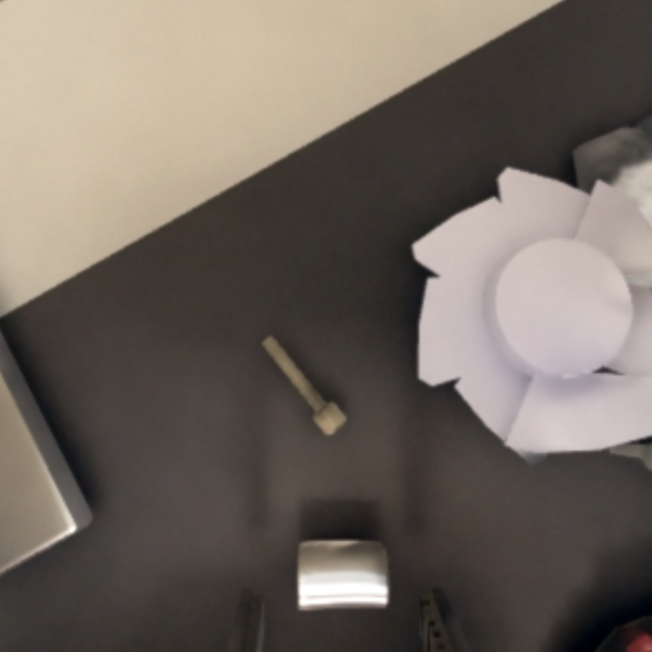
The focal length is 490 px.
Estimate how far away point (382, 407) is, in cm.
18.0
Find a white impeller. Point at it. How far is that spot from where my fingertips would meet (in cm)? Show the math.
Where the fingertips would meet: at (342, 611), depth ≈ 14.5 cm
White impeller: at (554, 309), depth ≈ 15.6 cm
Forward = object depth - fingertip depth = 15.6 - 14.5 = 1.1 cm
Right of the fingertips ≈ 6.8 cm
Down from the fingertips ≈ -8.9 cm
Straight-line distance = √(forward² + right² + down²) = √(1.1² + 6.8² + (-8.9)²) = 11.3 cm
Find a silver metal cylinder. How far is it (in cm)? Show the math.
Location: (361, 562)
Edges: (297, 575), (387, 575)
Apparent size = 387 - 297 = 90 px
Physical size ≈ 2.8 cm
Distance from the camera = focal length × physical size / apparent size = 490 × 2.8 / 90 = 15.2 cm
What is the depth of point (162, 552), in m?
0.172
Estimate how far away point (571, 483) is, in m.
0.176
